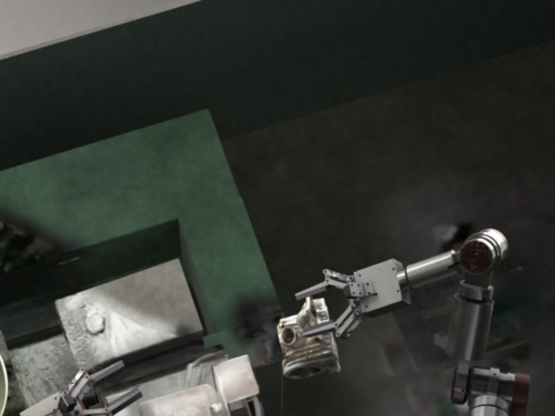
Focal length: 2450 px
<question>What's the difference between how far the spot at pixel column 356, row 55 is and how far the spot at pixel column 352, row 331 is from the camera?</question>
<answer>1.44 meters</answer>
<question>Give the depth of the spot at pixel column 142, row 408 relative to the camera.</question>
<answer>4.55 meters</answer>
<question>Please determine whether the spot at pixel column 490, row 385 is closer to the camera than the spot at pixel column 308, row 101. Answer yes or no.</question>
<answer>yes</answer>
<question>Please report the distance between the lens and the spot at pixel column 114, row 32.</question>
<answer>5.37 meters</answer>
<question>How far does the camera sit from the spot at pixel column 517, row 393?</question>
<answer>4.42 meters</answer>
<question>What is the distance between the spot at pixel column 352, row 331 and the spot at pixel column 490, row 385, measured point to point?</question>
<answer>0.27 meters</answer>
<question>Q: distance between the spot at pixel column 142, row 408 and the spot at pixel column 308, row 101?</question>
<answer>1.65 meters</answer>
